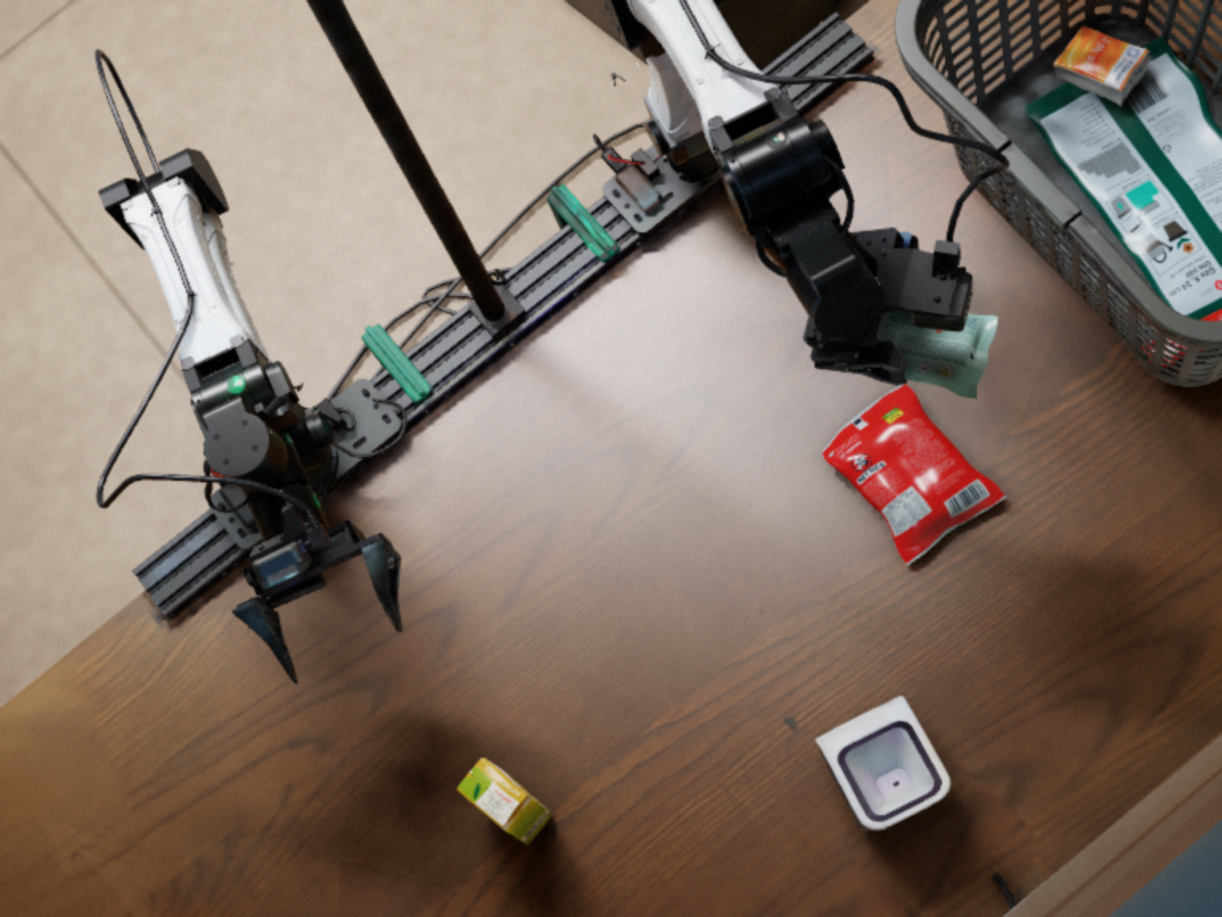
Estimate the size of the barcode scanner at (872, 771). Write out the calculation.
Physical size ~ 9.1 cm
Edges: (838, 789), (930, 743)
Size in pixels = sqrt((930 - 838)**2 + (789 - 743)**2) = 103 px
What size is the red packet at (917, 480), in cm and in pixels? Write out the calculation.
Physical size ~ 14.5 cm
Edges: (862, 410), (954, 528)
Size in pixels = sqrt((954 - 862)**2 + (528 - 410)**2) = 150 px
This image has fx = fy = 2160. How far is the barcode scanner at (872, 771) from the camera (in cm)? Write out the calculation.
Distance = focal length * physical size / size in pixels = 2160 * 9.1 / 103 = 190.8 cm
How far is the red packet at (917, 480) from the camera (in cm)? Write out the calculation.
Distance = focal length * physical size / size in pixels = 2160 * 14.5 / 150 = 208.8 cm
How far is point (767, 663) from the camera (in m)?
2.03
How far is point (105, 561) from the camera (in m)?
2.97
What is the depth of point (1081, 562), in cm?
200.7
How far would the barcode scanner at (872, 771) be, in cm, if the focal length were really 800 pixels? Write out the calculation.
Distance = focal length * physical size / size in pixels = 800 * 9.1 / 103 = 70.7 cm
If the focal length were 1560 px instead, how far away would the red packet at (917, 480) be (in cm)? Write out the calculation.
Distance = focal length * physical size / size in pixels = 1560 * 14.5 / 150 = 150.8 cm
